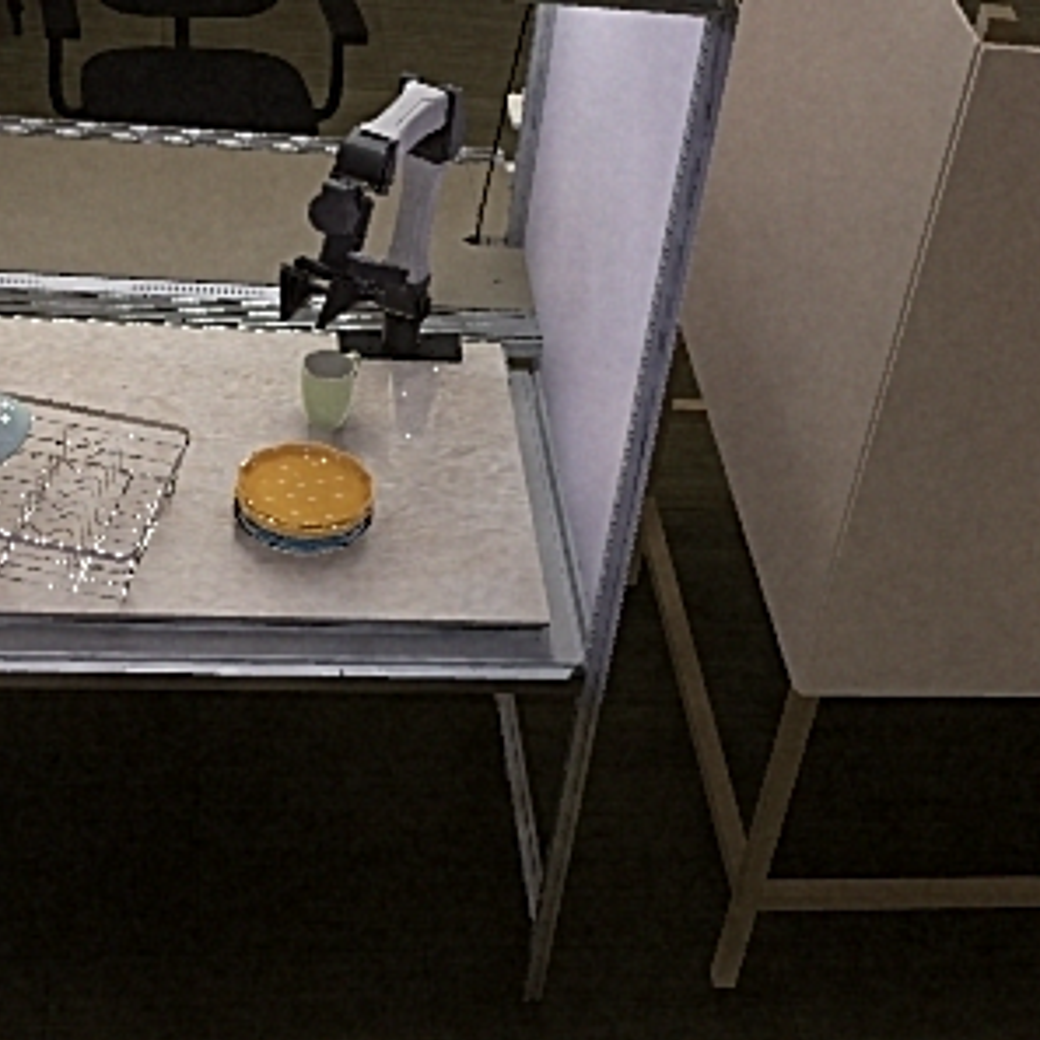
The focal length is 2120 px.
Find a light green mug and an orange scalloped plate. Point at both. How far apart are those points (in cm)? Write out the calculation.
Light green mug: pixel (320, 379), depth ≈ 317.6 cm
Orange scalloped plate: pixel (309, 488), depth ≈ 304.7 cm
Gap in the image plane ≈ 17.4 cm
Depth gap = 317.6 - 304.7 = 12.9 cm
Distance = √(gap in the image plane² + depth gap²) = √(17.4² + 12.9²) = 21.7 cm
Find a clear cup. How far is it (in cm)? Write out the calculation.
Location: (414, 397)
Opposite edges: (416, 364), (416, 437)
Size in the image = 437 - 364 = 73 px
True size ≈ 11.5 cm
Depth = focal length × true size / size in the image = 2120 × 11.5 / 73 = 334.0 cm
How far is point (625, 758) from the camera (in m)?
3.918
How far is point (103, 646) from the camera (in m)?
2.901
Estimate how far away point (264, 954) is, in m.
3.447
